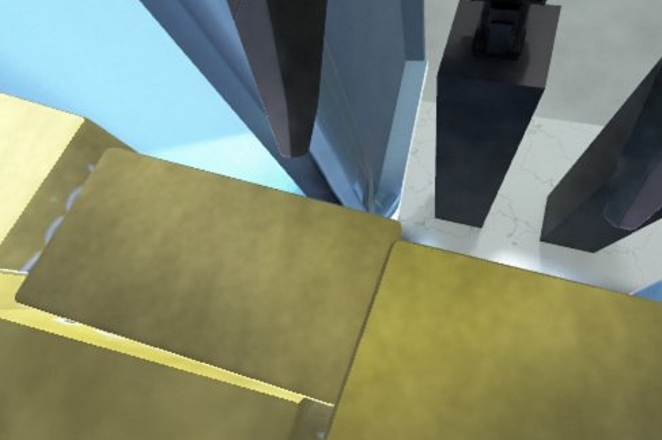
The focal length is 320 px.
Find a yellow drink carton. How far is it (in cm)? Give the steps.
Position in the image: (114, 266)
Opposite edges: (178, 356), (236, 178)
Size in pixels = √((236 - 178)² + (356 - 178)²) = 187 px
Actual size ≈ 2.7 cm
Distance = focal length × actual size / size in pixels = 320 × 2.7 / 187 = 4.6 cm
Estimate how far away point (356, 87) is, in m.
0.43
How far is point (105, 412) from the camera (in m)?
0.04
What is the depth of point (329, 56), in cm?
33.3
